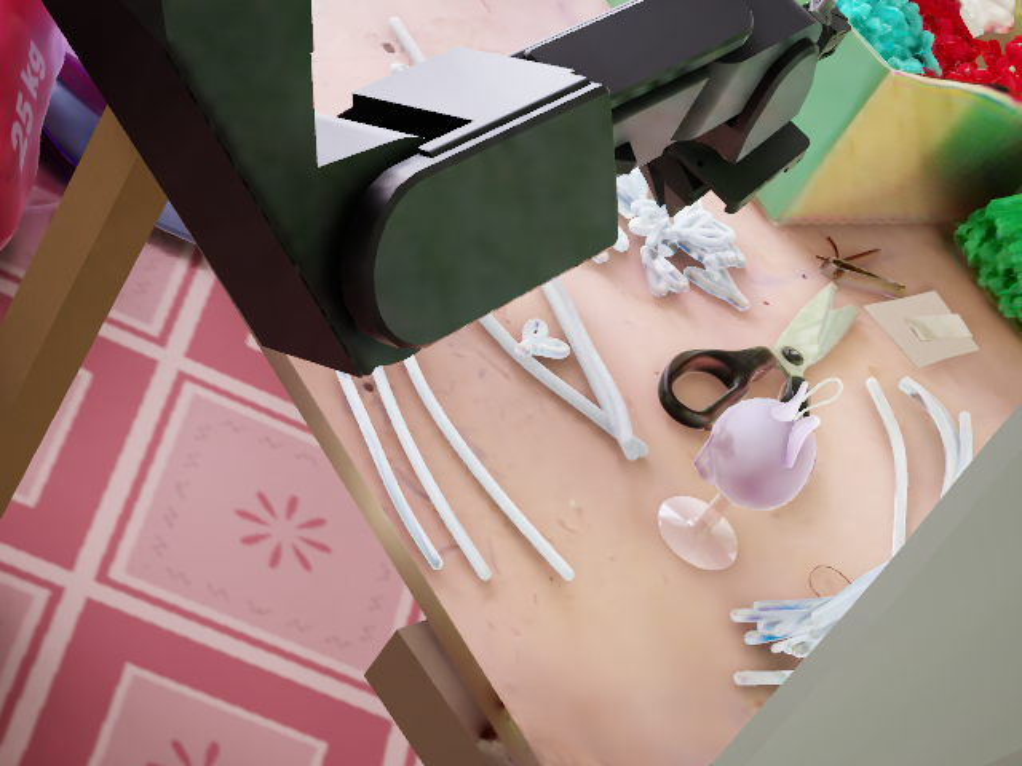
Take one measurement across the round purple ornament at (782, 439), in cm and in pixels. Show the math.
Real size ≈ 5.2 cm
Endpoints: (726, 411), (815, 456)
Size in the image = √((815 - 726)² + (456 - 411)²) = 100 px
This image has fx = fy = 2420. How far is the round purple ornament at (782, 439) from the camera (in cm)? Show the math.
Depth = focal length · real size / size in the image = 2420 · 5.2 / 100 = 125.8 cm
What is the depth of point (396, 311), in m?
1.010
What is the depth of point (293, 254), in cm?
98.5
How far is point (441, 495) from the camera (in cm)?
124.2
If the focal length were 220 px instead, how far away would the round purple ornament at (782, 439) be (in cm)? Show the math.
Depth = focal length · real size / size in the image = 220 · 5.2 / 100 = 11.4 cm
